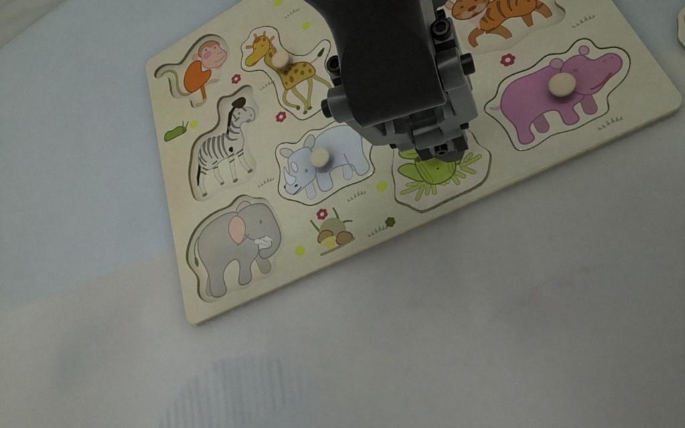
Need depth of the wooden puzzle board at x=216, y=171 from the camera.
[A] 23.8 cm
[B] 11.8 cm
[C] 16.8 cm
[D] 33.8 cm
D
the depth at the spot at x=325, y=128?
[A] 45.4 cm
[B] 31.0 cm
B
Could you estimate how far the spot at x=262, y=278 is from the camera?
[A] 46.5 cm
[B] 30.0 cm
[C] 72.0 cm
B
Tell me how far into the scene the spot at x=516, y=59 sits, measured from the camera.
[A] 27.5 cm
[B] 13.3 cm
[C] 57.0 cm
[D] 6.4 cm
A
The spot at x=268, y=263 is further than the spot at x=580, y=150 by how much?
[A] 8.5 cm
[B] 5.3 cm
B
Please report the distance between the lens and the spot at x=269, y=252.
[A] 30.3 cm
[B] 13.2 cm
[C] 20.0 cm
A
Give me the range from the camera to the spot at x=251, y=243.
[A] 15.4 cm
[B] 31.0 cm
B
